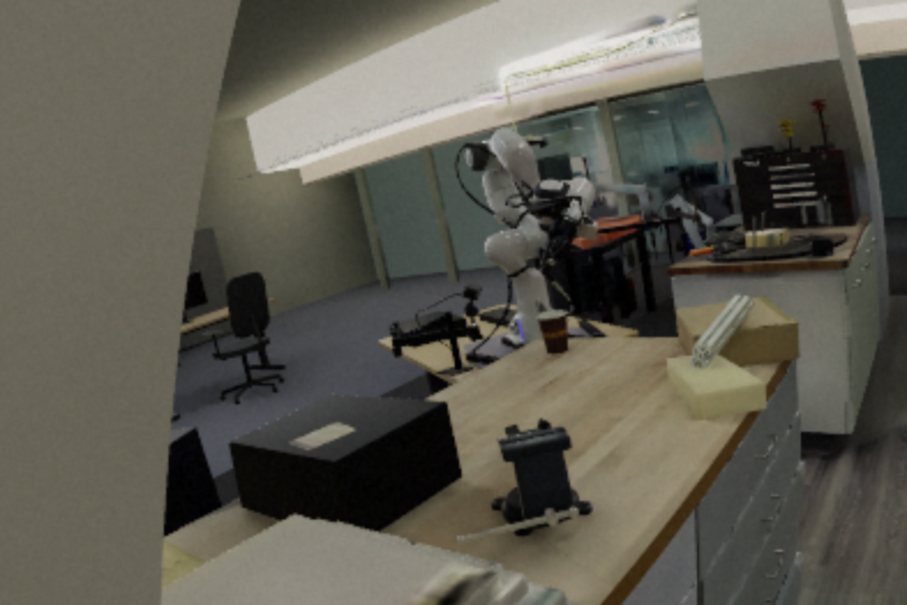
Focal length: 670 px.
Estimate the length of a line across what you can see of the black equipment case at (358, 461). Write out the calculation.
Actual size ≈ 41.3 cm
Endpoints: (231, 454), (461, 468)
Size in the image = √((461 - 231)² + (468 - 454)²) = 230 px
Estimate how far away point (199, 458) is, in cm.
234.3
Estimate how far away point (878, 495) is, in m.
2.122
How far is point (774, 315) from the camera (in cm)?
140.0
